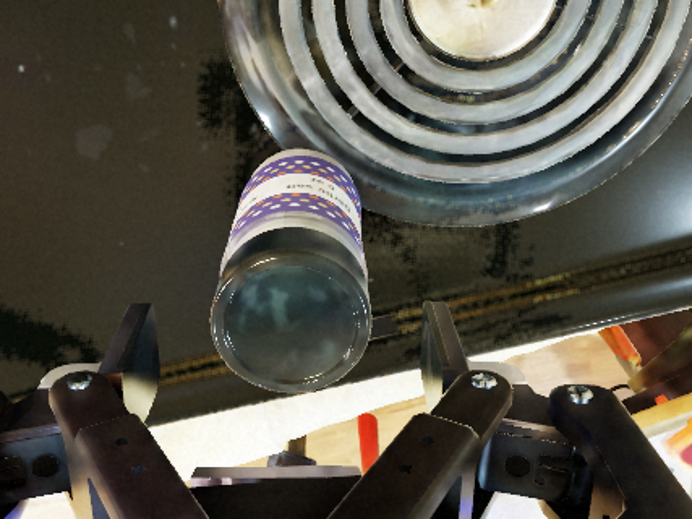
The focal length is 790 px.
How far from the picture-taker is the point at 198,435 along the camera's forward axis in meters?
0.427

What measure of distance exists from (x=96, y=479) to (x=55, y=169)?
0.212 meters

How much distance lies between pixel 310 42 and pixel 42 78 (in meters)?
0.105

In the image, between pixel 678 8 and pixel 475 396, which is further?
pixel 678 8

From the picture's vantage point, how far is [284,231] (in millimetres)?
227

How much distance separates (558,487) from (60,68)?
0.781 ft

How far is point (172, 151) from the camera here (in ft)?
1.031

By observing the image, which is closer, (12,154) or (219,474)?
(219,474)

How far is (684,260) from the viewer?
1.088 ft

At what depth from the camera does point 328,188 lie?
272mm

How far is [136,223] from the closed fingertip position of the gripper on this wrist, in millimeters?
134

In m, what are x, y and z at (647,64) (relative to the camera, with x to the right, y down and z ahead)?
(0.110, -0.071, 0.294)

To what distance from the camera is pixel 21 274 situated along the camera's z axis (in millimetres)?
333

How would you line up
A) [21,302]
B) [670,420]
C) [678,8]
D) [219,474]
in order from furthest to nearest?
[670,420] → [21,302] → [678,8] → [219,474]

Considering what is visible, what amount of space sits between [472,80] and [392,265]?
84mm

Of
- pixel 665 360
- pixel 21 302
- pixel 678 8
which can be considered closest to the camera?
pixel 678 8

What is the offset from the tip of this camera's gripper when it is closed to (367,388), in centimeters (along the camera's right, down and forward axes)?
(2.6, 5.2, 21.1)

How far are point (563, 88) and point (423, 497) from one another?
20.8cm

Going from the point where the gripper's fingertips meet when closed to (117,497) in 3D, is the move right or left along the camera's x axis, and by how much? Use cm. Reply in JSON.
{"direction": "left", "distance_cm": 2.1}

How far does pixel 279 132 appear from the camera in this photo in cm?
30.8

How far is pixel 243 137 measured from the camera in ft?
1.025

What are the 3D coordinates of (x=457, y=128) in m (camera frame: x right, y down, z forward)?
(0.048, -0.056, 0.341)

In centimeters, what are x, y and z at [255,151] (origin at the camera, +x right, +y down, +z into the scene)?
(-3.6, -4.3, 31.5)

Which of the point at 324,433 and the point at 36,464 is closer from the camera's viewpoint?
the point at 36,464

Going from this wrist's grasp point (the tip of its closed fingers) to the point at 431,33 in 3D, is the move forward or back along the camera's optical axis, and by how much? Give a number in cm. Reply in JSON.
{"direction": "forward", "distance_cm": 7.0}

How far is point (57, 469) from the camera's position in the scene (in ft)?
0.523

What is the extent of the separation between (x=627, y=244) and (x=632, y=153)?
40 millimetres
